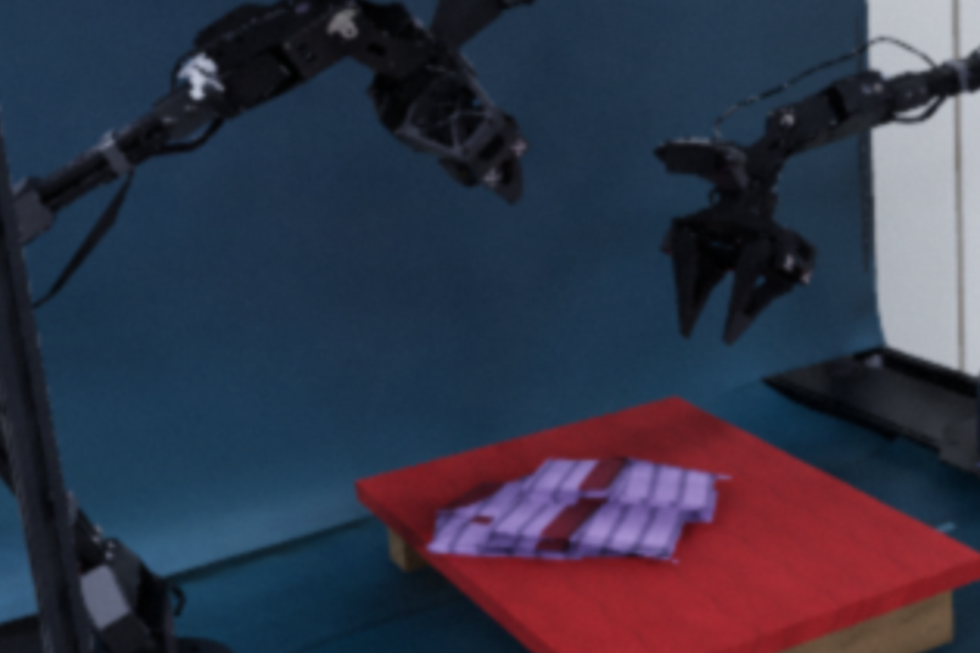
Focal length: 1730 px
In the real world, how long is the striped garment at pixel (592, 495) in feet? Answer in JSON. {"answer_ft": 0.8}
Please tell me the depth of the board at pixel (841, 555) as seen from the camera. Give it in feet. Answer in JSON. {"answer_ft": 4.9}
